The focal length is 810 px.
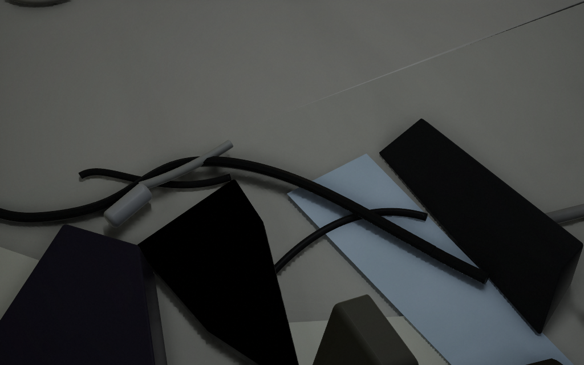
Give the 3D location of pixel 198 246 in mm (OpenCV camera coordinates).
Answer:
(-56, 39, 490)

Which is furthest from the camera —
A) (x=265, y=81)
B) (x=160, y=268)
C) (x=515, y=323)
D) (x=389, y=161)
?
(x=265, y=81)

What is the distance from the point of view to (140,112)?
57.8 centimetres

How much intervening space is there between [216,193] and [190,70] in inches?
4.96

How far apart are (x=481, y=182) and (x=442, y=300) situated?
2.80 inches

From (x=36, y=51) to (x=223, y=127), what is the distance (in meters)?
0.180

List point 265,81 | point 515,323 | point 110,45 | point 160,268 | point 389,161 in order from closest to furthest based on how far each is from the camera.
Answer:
point 515,323 → point 160,268 → point 389,161 → point 265,81 → point 110,45

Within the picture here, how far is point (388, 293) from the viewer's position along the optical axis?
0.463 m

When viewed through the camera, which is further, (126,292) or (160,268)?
(160,268)

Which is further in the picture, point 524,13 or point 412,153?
point 524,13

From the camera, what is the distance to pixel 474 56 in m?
0.566

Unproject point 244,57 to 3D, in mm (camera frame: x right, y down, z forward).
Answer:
(-35, -91, 596)

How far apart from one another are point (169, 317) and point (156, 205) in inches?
3.28

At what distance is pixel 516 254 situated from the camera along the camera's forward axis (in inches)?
17.43

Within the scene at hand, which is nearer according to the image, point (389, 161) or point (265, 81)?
point (389, 161)

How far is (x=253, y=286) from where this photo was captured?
46.8 centimetres

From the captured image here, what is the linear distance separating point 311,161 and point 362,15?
14.0 cm

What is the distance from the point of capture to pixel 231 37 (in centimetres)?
61.1

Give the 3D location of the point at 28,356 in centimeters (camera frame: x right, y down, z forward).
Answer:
(-14.2, 9.3, 43.7)

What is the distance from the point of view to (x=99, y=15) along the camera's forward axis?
64.7 cm

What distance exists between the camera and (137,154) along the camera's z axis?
0.555m

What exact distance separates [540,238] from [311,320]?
13.4 cm

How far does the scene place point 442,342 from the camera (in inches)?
17.37
